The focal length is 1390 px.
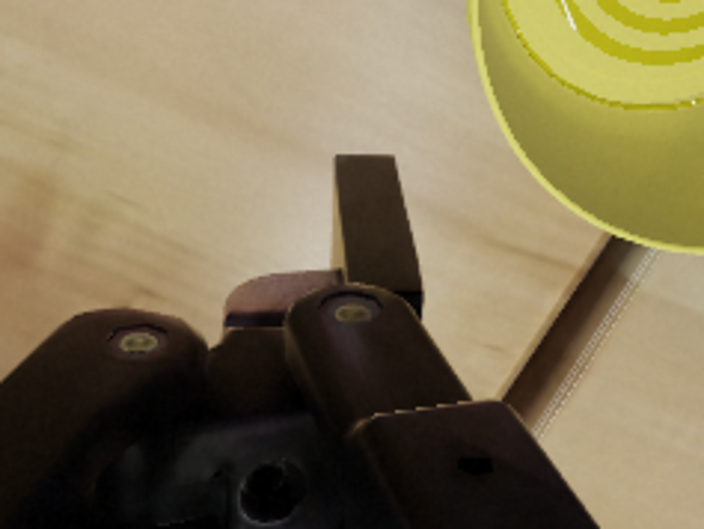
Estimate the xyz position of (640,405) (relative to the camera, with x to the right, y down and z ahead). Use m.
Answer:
(0.075, 0.037, 0.372)

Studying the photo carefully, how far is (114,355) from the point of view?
114mm

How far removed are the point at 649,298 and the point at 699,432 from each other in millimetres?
45

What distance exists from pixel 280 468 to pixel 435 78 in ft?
0.67

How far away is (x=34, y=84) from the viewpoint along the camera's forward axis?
300mm

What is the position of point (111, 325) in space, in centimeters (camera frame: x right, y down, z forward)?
(-2.1, 0.5, 11.9)

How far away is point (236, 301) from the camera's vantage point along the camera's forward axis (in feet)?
0.45

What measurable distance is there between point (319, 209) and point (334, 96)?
0.092 feet

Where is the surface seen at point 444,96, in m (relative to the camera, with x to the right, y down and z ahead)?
(0.021, -0.039, 0.321)

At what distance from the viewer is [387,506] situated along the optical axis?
96 mm

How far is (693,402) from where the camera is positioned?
375 millimetres

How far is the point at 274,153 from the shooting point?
319 millimetres

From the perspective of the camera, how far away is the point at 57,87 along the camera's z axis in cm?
30.1

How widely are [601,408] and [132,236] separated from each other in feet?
0.44

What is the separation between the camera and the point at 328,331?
119 mm

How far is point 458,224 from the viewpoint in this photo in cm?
33.7
